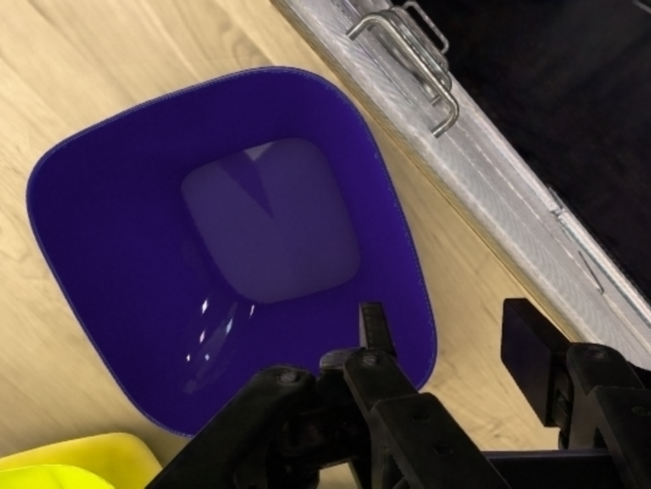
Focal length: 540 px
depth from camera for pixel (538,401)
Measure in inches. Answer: Around 5.5 in.
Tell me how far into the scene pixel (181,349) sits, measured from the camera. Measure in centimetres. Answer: Around 36.0 cm.
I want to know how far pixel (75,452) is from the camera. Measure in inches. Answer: Around 14.9 in.
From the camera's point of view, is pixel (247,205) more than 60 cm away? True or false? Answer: False.
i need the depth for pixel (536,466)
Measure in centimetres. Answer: Around 9.0 cm.
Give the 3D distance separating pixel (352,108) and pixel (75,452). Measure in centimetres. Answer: Around 31.1 cm.
